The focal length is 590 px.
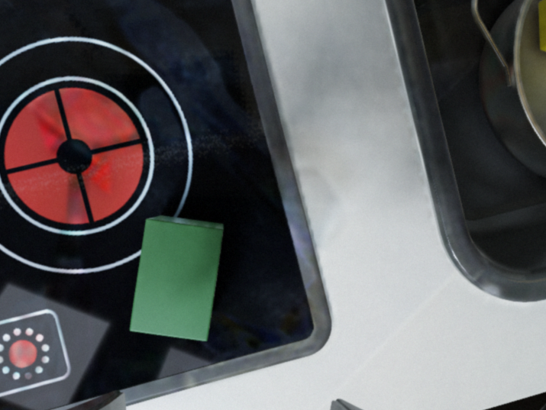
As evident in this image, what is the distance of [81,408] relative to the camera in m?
0.124

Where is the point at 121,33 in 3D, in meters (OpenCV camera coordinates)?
(-0.060, -0.068, 0.233)

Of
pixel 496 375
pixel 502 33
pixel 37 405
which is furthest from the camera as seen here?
pixel 502 33

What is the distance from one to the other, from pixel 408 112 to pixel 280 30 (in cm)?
6.3

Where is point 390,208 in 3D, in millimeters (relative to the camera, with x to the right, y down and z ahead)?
(49, 1, 247)

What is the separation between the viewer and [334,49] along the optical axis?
0.245 meters

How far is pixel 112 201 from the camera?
0.233 metres

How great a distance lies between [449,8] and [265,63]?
0.129 meters

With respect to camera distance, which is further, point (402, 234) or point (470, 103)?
point (470, 103)

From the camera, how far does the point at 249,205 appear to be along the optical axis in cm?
23.7

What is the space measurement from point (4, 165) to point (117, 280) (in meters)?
0.063

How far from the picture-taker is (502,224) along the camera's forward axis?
310mm

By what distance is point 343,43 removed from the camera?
0.245 metres

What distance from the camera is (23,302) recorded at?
230mm

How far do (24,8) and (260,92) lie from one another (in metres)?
0.097

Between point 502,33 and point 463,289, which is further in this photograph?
point 502,33

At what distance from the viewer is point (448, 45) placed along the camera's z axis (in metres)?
0.312
